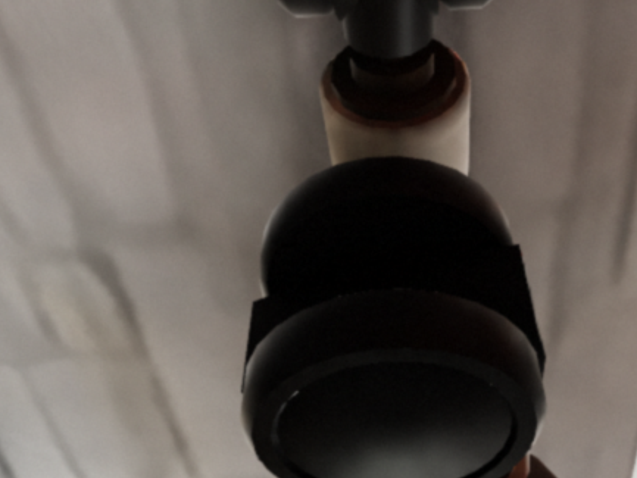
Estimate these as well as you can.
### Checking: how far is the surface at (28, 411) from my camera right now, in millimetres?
191

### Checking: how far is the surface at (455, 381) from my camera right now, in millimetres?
68

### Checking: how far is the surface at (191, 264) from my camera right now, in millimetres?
157

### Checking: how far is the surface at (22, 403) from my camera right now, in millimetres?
190

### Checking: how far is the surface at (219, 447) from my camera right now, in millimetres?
196

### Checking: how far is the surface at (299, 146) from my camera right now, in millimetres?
136

